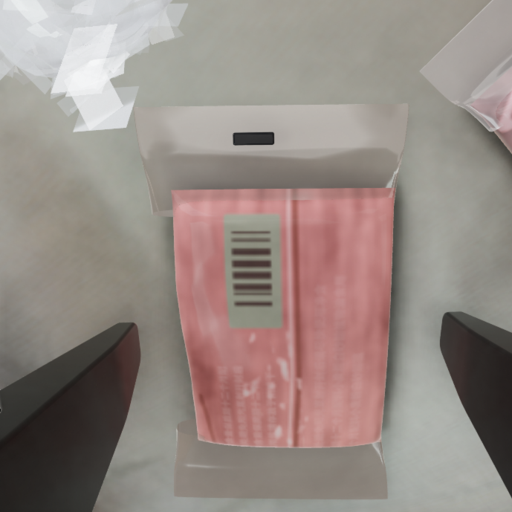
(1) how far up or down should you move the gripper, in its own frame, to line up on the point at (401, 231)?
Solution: 21 millimetres up
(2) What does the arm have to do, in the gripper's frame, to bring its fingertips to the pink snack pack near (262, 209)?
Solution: 7 millimetres to the left, 30 millimetres up, 8 millimetres forward
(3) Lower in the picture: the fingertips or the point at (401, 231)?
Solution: the fingertips
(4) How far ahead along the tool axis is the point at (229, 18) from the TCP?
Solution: 22 millimetres
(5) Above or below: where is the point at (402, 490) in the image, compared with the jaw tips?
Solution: below
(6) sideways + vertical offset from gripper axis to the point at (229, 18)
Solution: 14 millimetres to the left, 73 millimetres up
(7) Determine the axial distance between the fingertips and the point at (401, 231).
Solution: 15 millimetres
